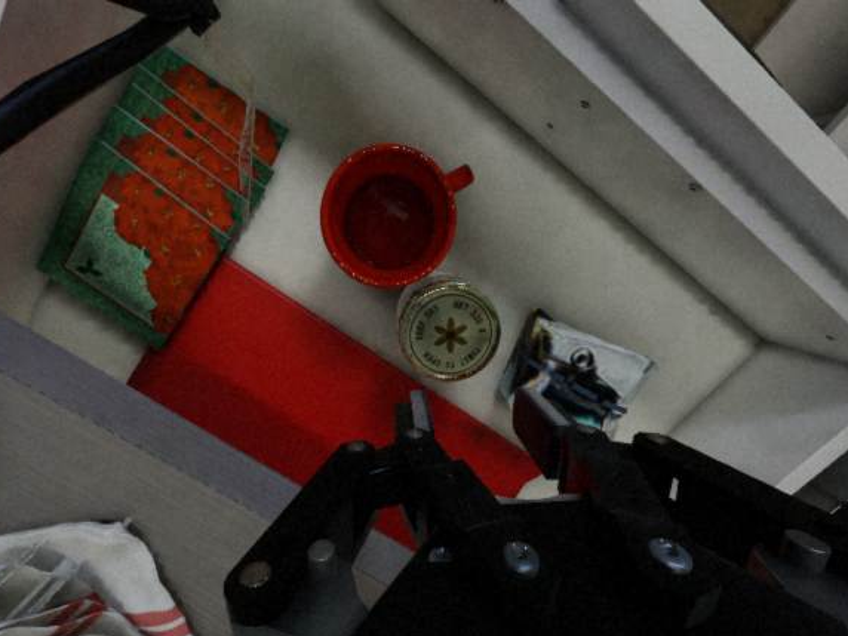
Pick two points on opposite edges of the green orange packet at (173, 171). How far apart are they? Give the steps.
Real size: about 21.8 cm
Opposite edges: (93, 306), (225, 86)
Apparent size = sqrt((225 - 93)^2 + (306 - 86)^2) = 257 px
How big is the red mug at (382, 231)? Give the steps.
Real size: about 9.1 cm
Opposite edges: (364, 284), (412, 148)
Apparent size = sqrt((412 - 364)^2 + (284 - 148)^2) = 144 px
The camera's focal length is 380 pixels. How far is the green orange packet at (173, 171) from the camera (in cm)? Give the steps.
Depth = focal length * real size / apparent size = 380 * 21.8 / 257 = 32.2 cm
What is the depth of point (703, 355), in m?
0.367
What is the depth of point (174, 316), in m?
0.340
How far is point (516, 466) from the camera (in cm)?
39.4
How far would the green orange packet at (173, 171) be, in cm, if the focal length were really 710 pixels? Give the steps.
Depth = focal length * real size / apparent size = 710 * 21.8 / 257 = 60.2 cm
